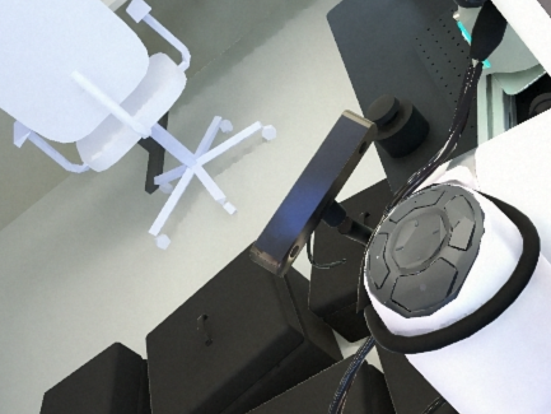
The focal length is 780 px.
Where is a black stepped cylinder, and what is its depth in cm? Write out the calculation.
Location: (410, 131)
Opposite edges: (373, 102), (418, 147)
Size in pixels = sqrt((418 - 373)**2 + (147 - 102)**2) = 64 px
Actual size ~ 9.5 cm
Distance = focal length * actual size / size in pixels = 780 * 9.5 / 64 = 115.8 cm
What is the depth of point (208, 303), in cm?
210.4
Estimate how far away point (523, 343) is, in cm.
36.0
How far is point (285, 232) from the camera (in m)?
0.719
